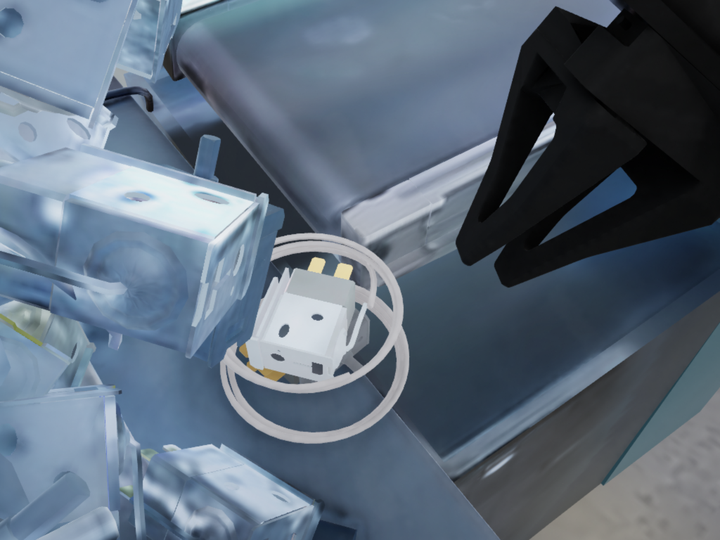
The depth at the spot at column 96, row 320 is 0.126 m.
The depth at the spot at column 635, row 387 is 0.704 m.
The depth at the boxy electrical component near column 318, row 326 is 0.301 m.
The depth at the spot at column 304, row 499 is 0.219 m.
The depth at the spot at column 217, row 67 is 0.433 m.
The depth at the spot at column 608, row 188 is 0.724 m.
